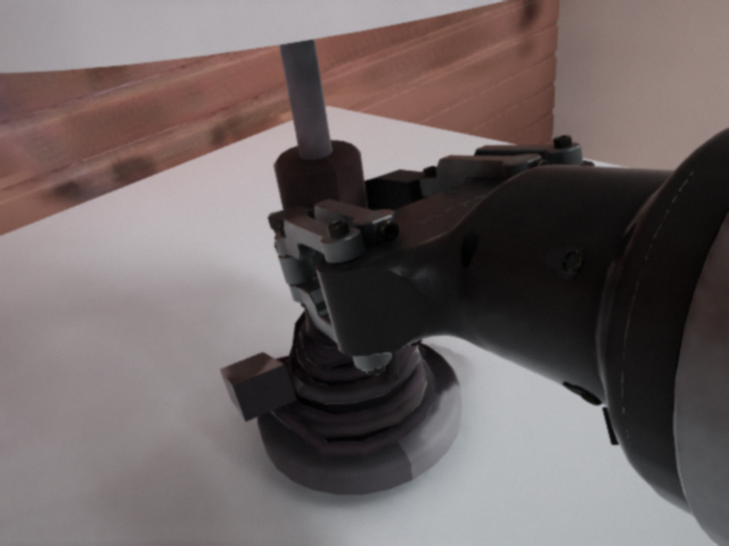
Measured from the camera, the point at (346, 19) is 0.109 m away.
Comparing the point at (355, 355) with the point at (717, 480), the object at greater depth is the point at (355, 355).
Between the point at (247, 371) and the point at (213, 17), the more distant from the lens is the point at (247, 371).
From the viewpoint of this photo, the point at (236, 382) is 0.264 m away.
A straight line from the point at (236, 382) to the point at (400, 451) would be 0.078 m long.
The camera is separated from the point at (400, 451) by 0.268 m.
